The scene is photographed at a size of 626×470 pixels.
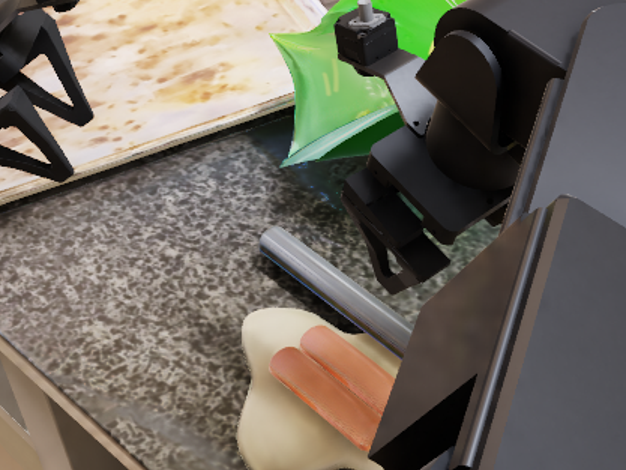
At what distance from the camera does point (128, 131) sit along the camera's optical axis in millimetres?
1068

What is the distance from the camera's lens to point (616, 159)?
482 mm

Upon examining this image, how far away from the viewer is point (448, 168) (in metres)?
0.640

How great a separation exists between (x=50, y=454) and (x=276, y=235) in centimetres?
54.5

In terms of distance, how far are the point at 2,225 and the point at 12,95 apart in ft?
0.731

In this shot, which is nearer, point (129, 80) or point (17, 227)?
point (17, 227)

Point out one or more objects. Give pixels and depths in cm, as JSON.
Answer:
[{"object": "long grey cylinder", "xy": [302, 268], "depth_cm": 89.0}]

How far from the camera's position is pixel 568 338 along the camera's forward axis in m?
0.390

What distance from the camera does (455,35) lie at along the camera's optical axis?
56.7cm

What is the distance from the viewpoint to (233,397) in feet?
2.752

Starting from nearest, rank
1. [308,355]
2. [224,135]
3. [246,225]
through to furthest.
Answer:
[308,355] → [246,225] → [224,135]

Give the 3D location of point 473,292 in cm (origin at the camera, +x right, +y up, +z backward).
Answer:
(5.6, -2.0, -44.1)

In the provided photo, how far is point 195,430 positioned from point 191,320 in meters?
0.101

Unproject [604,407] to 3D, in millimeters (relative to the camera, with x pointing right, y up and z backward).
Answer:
(88, -52, -382)

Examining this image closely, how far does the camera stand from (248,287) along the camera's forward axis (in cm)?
91.6

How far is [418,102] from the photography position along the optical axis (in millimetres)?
665
